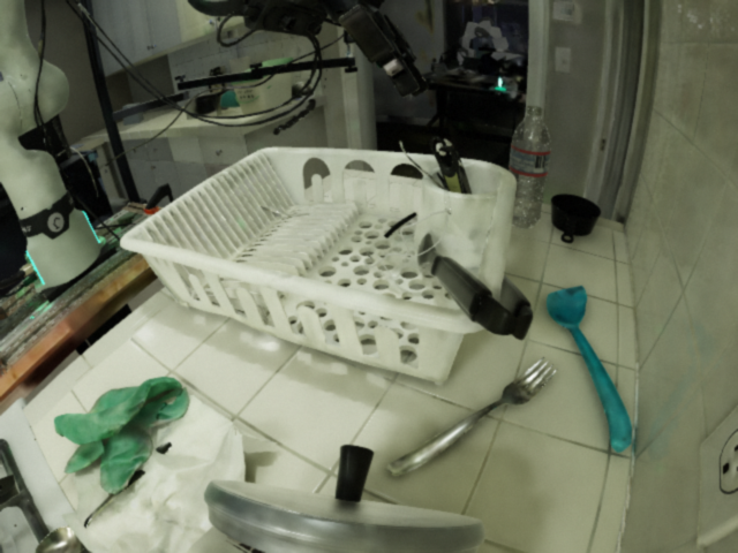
Give the depth of the white dish rack near <227, 218> relative to the camera. Report lengths in centimeters. Roughly is fine.
Answer:
I'd estimate 53 cm.
Give the depth of the fork near <396, 467> relative to the camera. Report lengths in centimeters. Roughly is fine.
Answer:
I'd estimate 27 cm.
Give the depth of the teal utensil near <573, 312> relative to the camera. Report lengths in centimeters. Roughly is fine.
Answer:
I'd estimate 39 cm.
Give the depth of the green cloth near <123, 432> relative to the camera. Report lengths in centimeters. Roughly is fine.
Answer:
I'd estimate 28 cm.
Give the depth of the clear plastic bottle near <526, 139> relative to the camera. Report lengths in centimeters. Roughly is fine.
Answer:
I'd estimate 47 cm.
Give the depth of the point at <106, 283> relative to the camera. Report lengths in centimeters. Roughly is fine.
Answer:
I'd estimate 58 cm.
Guess how far the black measuring cup near <580, 210> is from the lens. Report lengths in centimeters. Roughly is fine.
Answer:
Looks like 57 cm.
Compute the depth of the point at <712, 207> in camera coordinates. Report lengths in centimeters. Roughly is fine.
Answer:
Somewhere near 21 cm.
